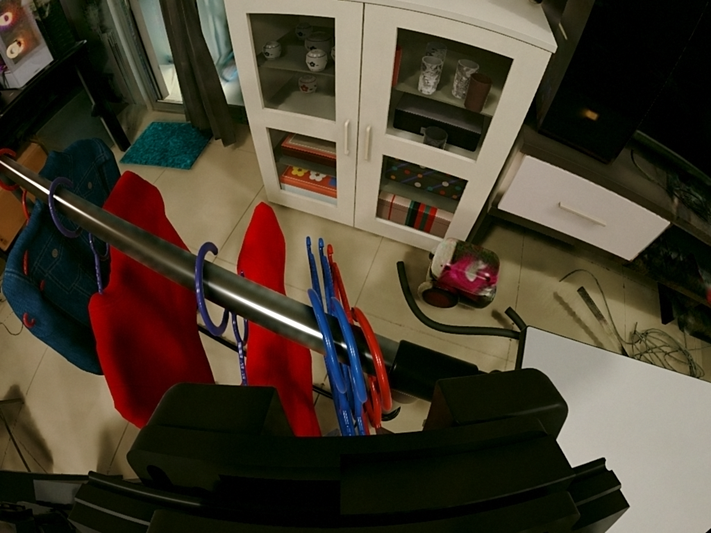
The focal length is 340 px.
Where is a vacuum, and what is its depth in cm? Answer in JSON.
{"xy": [450, 259], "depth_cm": 105.3}
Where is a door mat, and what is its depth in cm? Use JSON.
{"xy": [183, 150], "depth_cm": 158.6}
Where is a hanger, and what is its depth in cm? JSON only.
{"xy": [334, 373], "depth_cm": 17.2}
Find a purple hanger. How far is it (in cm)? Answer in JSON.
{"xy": [58, 182], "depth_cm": 23.8}
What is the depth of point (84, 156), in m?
0.458
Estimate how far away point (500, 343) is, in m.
1.161
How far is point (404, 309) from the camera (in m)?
1.220
